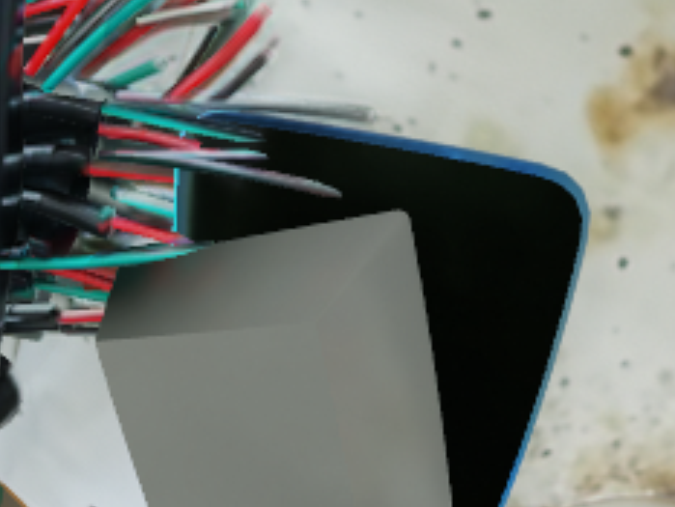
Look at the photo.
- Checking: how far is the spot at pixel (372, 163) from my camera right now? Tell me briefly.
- About 10.0 cm from the camera.
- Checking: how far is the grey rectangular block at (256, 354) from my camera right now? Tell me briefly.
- About 9.0 cm from the camera.
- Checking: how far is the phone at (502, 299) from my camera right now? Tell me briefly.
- About 9.9 cm from the camera.
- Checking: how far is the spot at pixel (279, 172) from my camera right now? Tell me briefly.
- About 10.6 cm from the camera.
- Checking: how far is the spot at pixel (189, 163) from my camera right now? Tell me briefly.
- About 10.9 cm from the camera.
